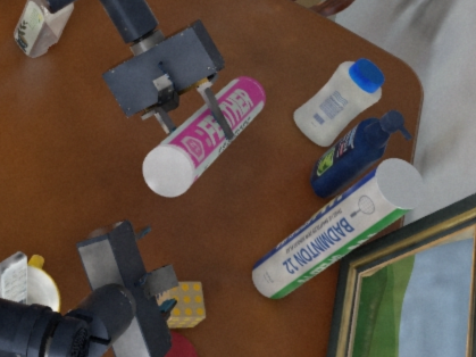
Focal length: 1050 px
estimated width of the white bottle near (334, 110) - 7 centimetres.
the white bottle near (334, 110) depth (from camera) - 173 centimetres.
